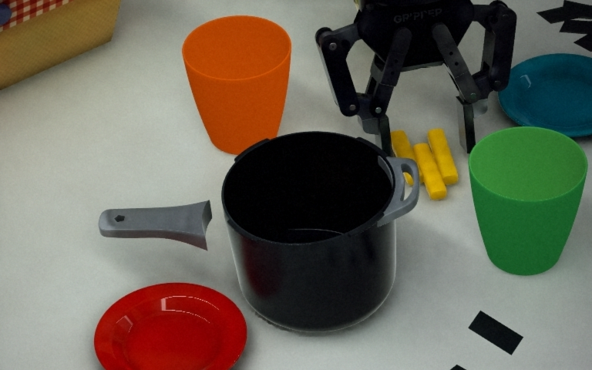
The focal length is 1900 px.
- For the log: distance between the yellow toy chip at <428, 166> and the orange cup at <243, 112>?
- about 0.4 feet
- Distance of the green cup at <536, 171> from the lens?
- about 4.2 feet
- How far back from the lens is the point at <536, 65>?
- about 4.7 feet
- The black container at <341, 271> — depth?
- about 3.9 feet
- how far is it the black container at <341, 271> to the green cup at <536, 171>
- about 0.6 feet
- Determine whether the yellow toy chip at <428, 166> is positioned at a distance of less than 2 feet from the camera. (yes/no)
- no
